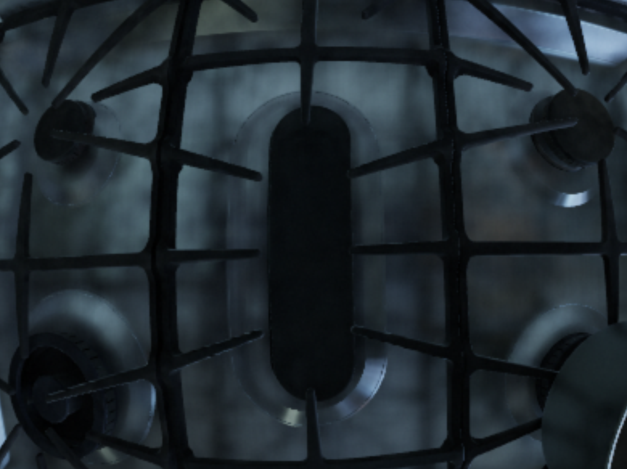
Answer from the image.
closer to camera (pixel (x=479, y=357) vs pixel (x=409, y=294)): pixel (x=479, y=357)
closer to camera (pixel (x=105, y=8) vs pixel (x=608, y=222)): pixel (x=608, y=222)
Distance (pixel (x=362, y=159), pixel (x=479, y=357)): 18.5 centimetres
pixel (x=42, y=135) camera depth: 34.0 centimetres
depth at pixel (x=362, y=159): 34.8 centimetres
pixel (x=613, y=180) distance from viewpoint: 35.0 centimetres
